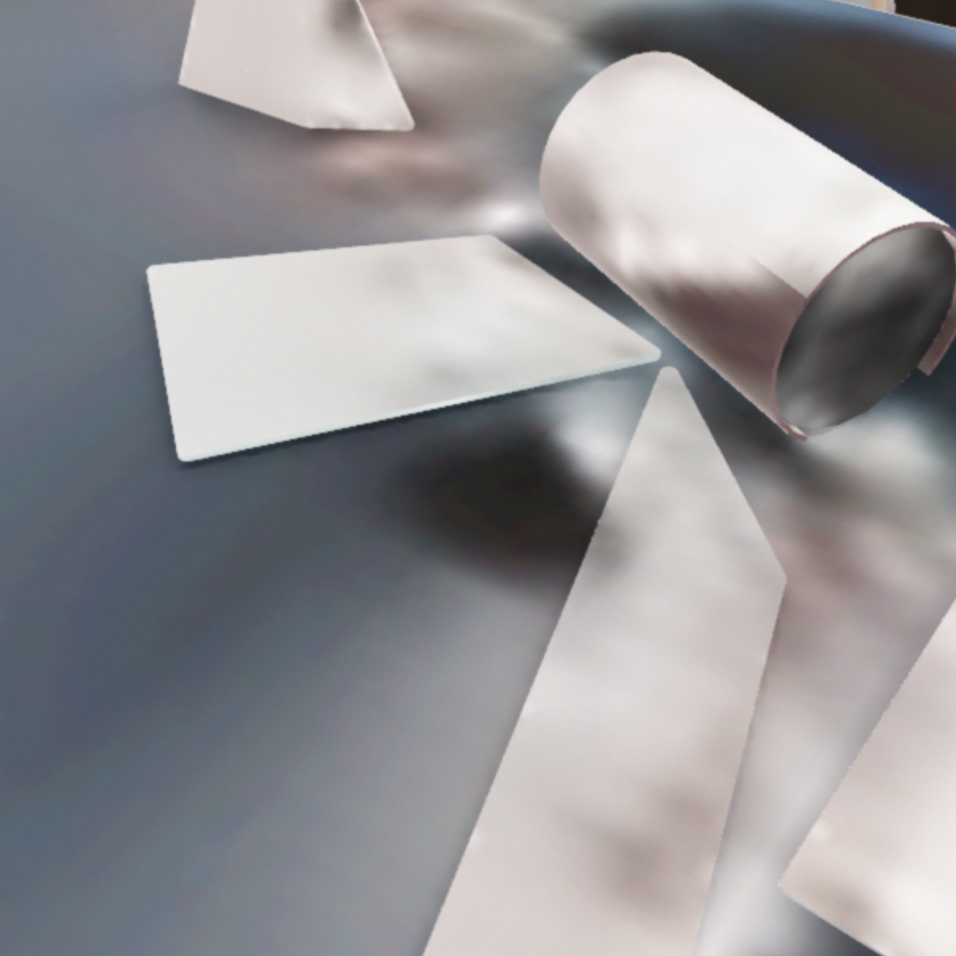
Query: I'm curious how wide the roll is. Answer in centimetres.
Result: about 2.5cm
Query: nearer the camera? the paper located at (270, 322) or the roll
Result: the roll
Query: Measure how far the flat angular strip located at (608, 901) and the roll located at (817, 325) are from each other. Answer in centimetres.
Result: about 6.2cm
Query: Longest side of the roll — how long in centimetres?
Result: about 4.9cm
